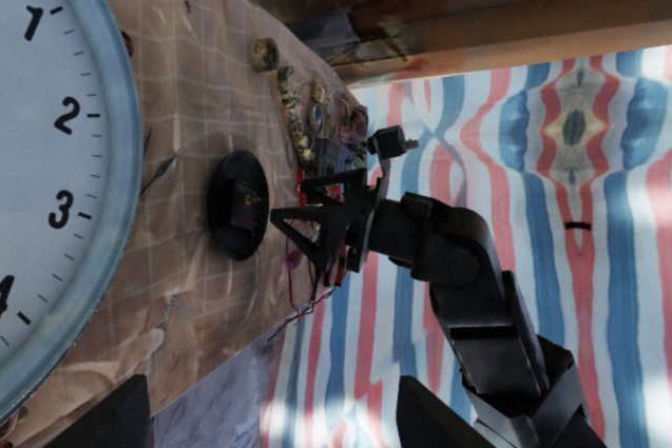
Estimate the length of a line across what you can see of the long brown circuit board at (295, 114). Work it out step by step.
Actual size: about 15.1 cm
Edges: (279, 67), (310, 158)
Size in the image = sqrt((310 - 279)^2 + (158 - 67)^2) = 96 px
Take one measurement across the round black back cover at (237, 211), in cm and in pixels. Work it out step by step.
Actual size: about 13.0 cm
Edges: (237, 149), (237, 261)
Size in the image = 261 - 149 = 112 px
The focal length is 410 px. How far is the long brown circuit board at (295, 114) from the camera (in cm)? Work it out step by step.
Depth = focal length * actual size / size in the image = 410 * 15.1 / 96 = 64.5 cm
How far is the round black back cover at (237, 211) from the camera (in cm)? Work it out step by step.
Depth = focal length * actual size / size in the image = 410 * 13.0 / 112 = 47.6 cm
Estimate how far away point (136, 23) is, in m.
0.35
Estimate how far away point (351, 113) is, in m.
0.83
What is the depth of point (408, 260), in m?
0.40
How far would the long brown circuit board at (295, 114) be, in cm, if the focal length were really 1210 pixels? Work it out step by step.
Depth = focal length * actual size / size in the image = 1210 * 15.1 / 96 = 190.3 cm
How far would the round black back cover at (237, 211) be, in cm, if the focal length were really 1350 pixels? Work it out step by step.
Depth = focal length * actual size / size in the image = 1350 * 13.0 / 112 = 156.7 cm
